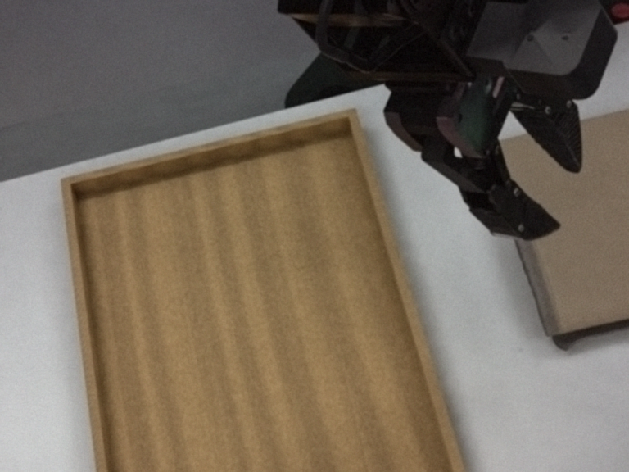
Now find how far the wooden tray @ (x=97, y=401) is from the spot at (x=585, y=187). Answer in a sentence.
Measured in 3D, the distance from the spot at (x=585, y=187) to the wooden tray @ (x=97, y=401) is 42.1 centimeters.
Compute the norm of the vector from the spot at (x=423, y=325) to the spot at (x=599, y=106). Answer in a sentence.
The direct distance between the spot at (x=423, y=325) and the spot at (x=599, y=106) works out to 26.3 centimeters.
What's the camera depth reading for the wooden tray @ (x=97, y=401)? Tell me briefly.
The depth of the wooden tray @ (x=97, y=401) is 103.3 centimeters.
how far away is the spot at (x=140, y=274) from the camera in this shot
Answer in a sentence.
From the lens, the spot at (x=140, y=274) is about 111.7 centimeters away.
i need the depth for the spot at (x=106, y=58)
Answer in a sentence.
Judging by eye, the spot at (x=106, y=58) is 235.2 centimeters from the camera.
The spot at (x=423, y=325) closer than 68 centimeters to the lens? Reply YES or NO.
NO.
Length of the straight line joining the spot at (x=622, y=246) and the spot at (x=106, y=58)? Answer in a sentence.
A string stretched from the spot at (x=622, y=246) to the spot at (x=106, y=58) would measure 146.4 centimeters.
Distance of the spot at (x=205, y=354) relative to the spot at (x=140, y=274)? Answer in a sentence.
The estimated distance from the spot at (x=205, y=354) to the spot at (x=140, y=274) is 9.8 centimeters.
